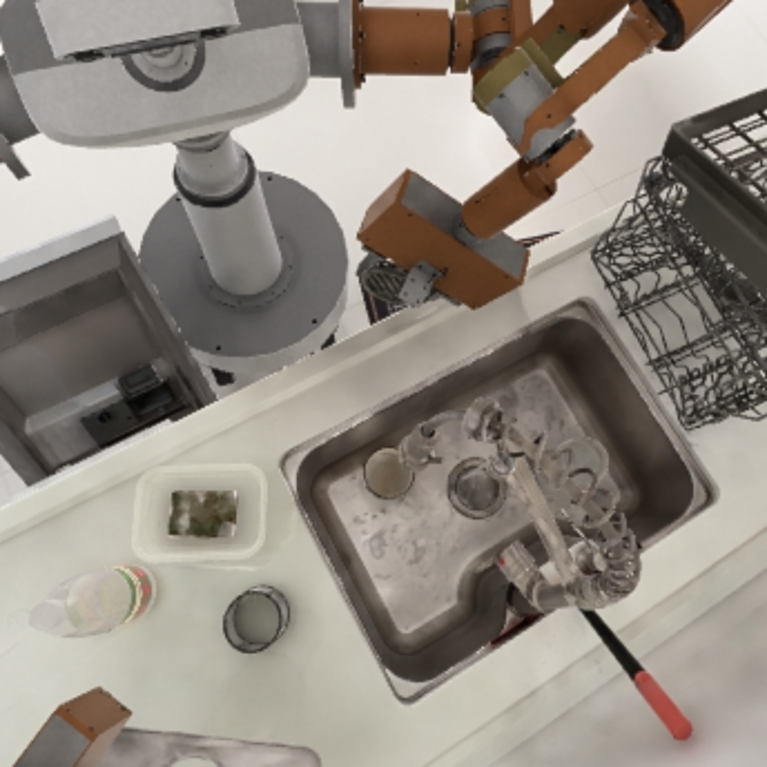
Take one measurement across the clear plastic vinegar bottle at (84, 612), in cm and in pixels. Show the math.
Real size ≈ 7.4 cm
Edge pixels: (71, 577), (93, 635)
Size in the image = √((93 − 71)² + (635 − 577)²) = 62 px
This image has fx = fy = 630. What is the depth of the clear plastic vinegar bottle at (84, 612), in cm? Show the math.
Distance = focal length × real size / size in the image = 630 × 7.4 / 62 = 75.2 cm
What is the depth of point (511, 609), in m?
0.976
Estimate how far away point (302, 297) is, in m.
1.638
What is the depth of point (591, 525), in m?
0.511
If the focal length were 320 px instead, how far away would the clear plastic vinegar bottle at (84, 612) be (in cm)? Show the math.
Distance = focal length × real size / size in the image = 320 × 7.4 / 62 = 38.2 cm
